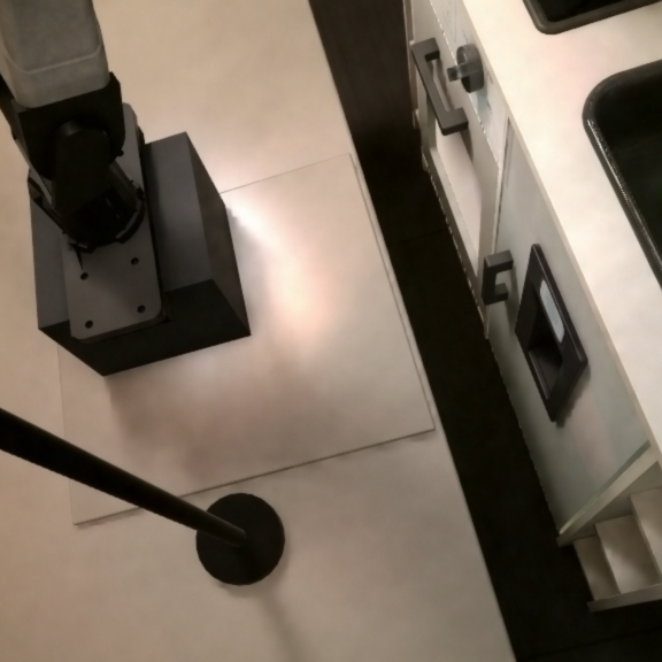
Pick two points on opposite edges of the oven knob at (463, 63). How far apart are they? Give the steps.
True size ≈ 3.9 cm
Edges: (459, 47), (470, 92)
Size in pixels = √((470 - 459)² + (92 - 47)²) = 46 px
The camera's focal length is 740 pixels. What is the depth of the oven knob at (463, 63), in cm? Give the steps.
Distance from the camera = focal length × true size / size in pixels = 740 × 3.9 / 46 = 62.7 cm
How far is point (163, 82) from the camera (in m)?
0.791
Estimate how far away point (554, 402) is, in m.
0.683
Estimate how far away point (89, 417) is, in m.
0.652
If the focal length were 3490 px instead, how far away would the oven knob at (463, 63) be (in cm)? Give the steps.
Distance from the camera = focal length × true size / size in pixels = 3490 × 3.9 / 46 = 295.9 cm
